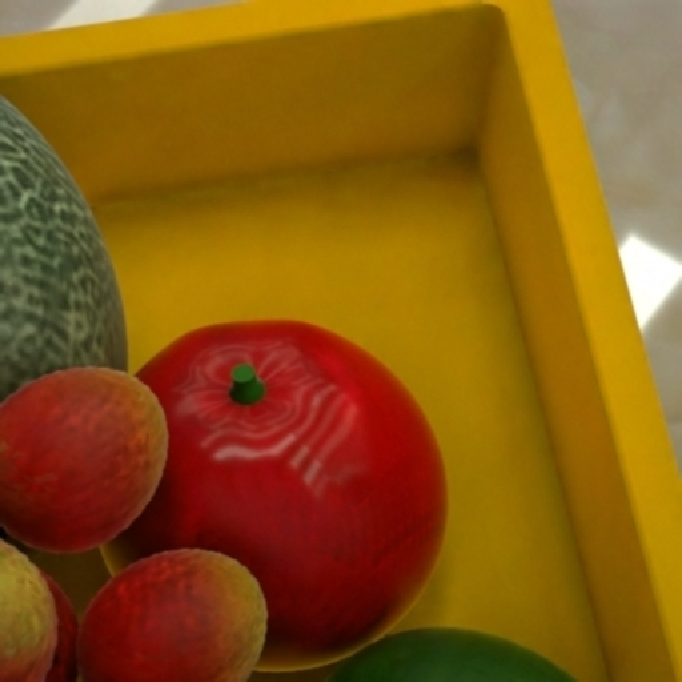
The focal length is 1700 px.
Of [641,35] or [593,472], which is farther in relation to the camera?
[641,35]

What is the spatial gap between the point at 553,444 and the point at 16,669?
0.17 meters

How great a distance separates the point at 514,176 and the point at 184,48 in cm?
8.7

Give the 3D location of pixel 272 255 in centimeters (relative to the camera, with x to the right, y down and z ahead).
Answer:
(-1.8, -2.3, 44.7)

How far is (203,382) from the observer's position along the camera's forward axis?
0.36m

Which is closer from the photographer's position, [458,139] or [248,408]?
[248,408]

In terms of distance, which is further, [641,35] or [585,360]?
[641,35]

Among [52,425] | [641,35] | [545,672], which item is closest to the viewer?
[52,425]

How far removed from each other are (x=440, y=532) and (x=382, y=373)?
38 millimetres

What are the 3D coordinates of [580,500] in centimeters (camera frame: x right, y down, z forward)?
(5.6, 3.7, 39.7)

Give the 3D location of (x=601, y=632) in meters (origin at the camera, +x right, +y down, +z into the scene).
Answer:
(0.060, 0.068, 0.394)

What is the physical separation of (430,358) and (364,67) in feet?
0.25

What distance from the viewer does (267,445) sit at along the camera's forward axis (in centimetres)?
35.0

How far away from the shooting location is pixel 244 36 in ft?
1.35

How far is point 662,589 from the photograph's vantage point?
340 mm

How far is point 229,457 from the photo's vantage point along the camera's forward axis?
1.147ft

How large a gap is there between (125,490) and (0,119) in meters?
0.09

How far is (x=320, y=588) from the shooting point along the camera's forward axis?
0.35m

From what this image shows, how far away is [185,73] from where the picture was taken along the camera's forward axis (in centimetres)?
41.8

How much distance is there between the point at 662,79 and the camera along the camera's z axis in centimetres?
47.9

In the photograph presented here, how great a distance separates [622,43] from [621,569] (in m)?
0.18

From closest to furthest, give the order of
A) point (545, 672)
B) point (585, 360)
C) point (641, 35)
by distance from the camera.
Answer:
1. point (545, 672)
2. point (585, 360)
3. point (641, 35)

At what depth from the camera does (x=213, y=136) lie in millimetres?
440
